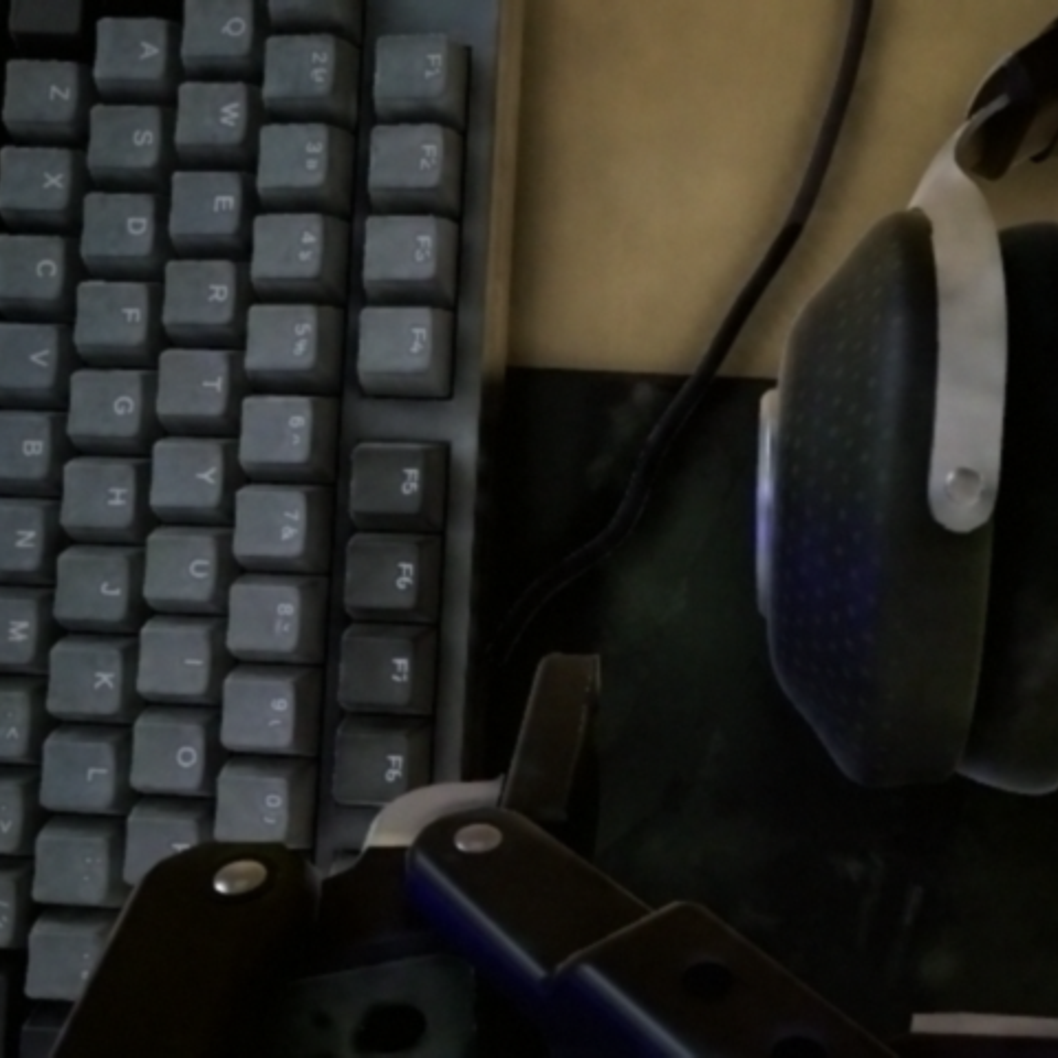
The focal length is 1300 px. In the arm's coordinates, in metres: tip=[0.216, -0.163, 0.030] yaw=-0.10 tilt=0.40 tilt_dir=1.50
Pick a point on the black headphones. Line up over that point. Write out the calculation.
Black headphones: pixel (898, 591)
Where the gripper would land: (896, 677)
Offset right in the image ≈ -0.001 m
Offset up in the image ≈ 0.013 m
Image right, in the arm's axes = (cos(yaw), sin(yaw)) = (cos(-0.10), sin(-0.10)) = (0.995, -0.100)
Image up, in the arm's axes = (-sin(yaw), cos(yaw)) = (0.100, 0.995)
Move = offset right × image right + offset up × image up = -0.001 × (0.995, -0.100) + 0.013 × (0.100, 0.995) = (0.000, 0.013) m
New position = tip + move = (0.216, -0.163) + (0.000, 0.013) = (0.216, -0.150) m
Distance to move = √(0.000² + 0.013²) = 0.013 m
Lined up before the move (within 0.02 m)? 0.013 < 0.02, so yes
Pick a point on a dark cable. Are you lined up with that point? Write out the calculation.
Dark cable: pixel (739, 316)
Where the gripper would land: (896, 677)
Offset right in the image ≈ -0.026 m
Offset up in the image ≈ 0.077 m
Image right, in the arm's axes = (cos(yaw), sin(yaw)) = (cos(-0.10), sin(-0.10)) = (0.995, -0.100)
Image up, in the arm's axes = (-sin(yaw), cos(yaw)) = (0.100, 0.995)
Move = offset right × image right + offset up × image up = -0.026 × (0.995, -0.100) + 0.077 × (0.100, 0.995) = (-0.018, 0.079) m
New position = tip + move = (0.216, -0.163) + (-0.018, 0.079) = (0.198, -0.084) m
Distance to move = √((-0.018)² + 0.079²) = 0.081 m
Lined up (within 0.02 m)? 0.081 ≥ 0.02, so no
